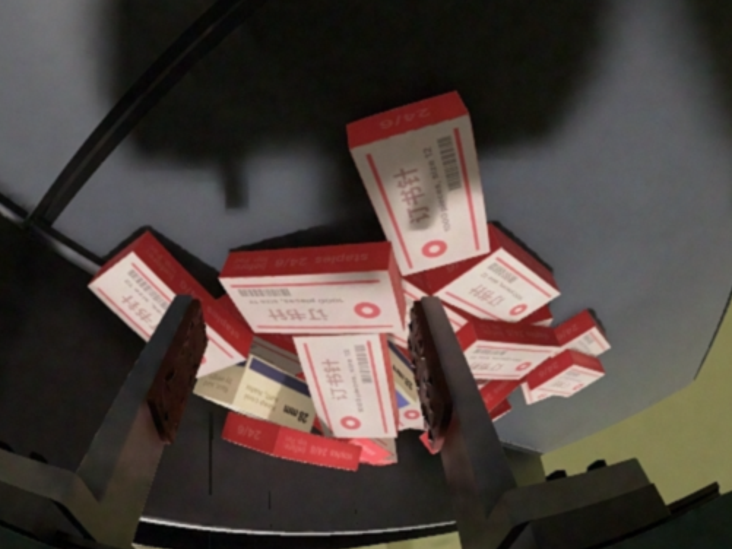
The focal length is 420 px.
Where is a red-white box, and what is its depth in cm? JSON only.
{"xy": [347, 370], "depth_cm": 17.9}
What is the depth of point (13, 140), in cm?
12.5
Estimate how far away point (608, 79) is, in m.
0.127
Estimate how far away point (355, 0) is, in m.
0.107
